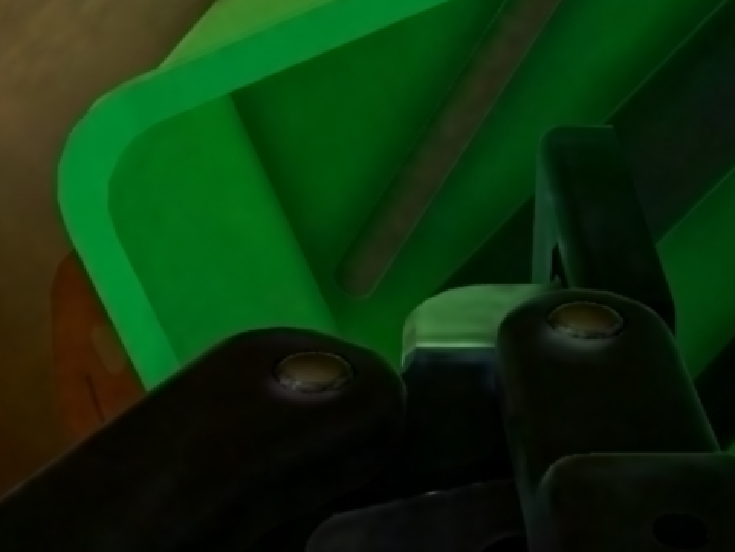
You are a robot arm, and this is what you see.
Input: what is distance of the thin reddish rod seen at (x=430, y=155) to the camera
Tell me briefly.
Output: The thin reddish rod seen at (x=430, y=155) sits about 23.4 cm away.
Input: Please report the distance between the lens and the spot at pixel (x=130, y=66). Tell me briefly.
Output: 24.0 cm, roughly.
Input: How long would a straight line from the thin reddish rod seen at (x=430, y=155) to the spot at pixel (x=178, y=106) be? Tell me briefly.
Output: It comes to 7.3 cm.
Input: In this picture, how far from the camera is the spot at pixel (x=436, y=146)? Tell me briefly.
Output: That's 23.3 cm.
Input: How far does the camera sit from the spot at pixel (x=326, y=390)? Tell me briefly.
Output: Approximately 11.4 cm.
